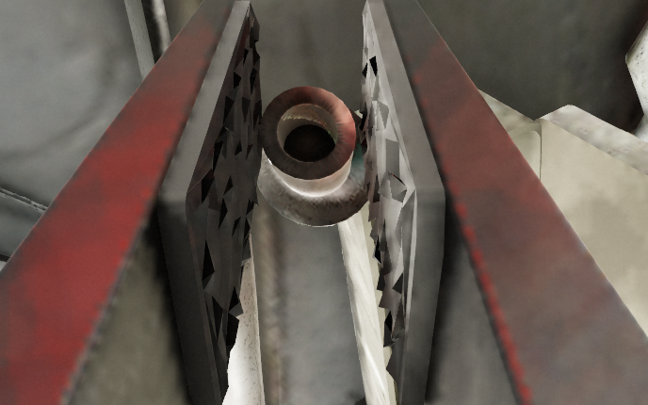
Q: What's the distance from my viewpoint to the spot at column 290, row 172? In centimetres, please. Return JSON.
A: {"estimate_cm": 8.2}
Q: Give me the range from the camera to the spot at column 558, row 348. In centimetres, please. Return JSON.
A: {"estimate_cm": 2.9}
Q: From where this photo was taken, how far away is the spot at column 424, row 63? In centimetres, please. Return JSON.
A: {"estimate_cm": 6.1}
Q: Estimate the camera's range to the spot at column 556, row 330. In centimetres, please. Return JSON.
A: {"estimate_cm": 3.0}
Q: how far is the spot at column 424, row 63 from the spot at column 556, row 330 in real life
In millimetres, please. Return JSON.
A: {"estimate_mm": 37}
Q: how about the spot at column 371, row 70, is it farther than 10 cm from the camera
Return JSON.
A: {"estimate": false}
